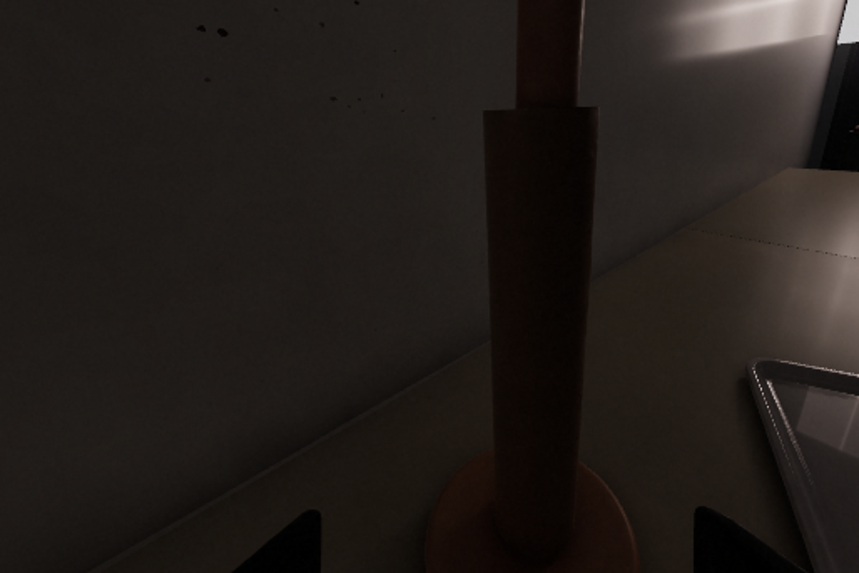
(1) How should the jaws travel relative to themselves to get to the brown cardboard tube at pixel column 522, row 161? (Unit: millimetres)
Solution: That's 9mm to the right, 115mm up and 42mm forward.
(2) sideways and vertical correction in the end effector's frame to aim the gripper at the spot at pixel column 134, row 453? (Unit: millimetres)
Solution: To line the gripper up with the spot at pixel column 134, row 453 in its own frame, it should move 226mm to the left and 50mm down.
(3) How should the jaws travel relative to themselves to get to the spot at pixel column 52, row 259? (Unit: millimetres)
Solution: That's 231mm to the left, 74mm up and 92mm forward.
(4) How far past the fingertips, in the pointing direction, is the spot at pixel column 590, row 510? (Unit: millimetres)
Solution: I'd say 139mm.
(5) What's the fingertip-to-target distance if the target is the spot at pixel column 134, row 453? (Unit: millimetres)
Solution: It measures 268mm.
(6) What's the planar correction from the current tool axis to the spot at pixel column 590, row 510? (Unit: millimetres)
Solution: To line the gripper up with the spot at pixel column 590, row 510 in its own frame, it should move 63mm to the right and 89mm down.
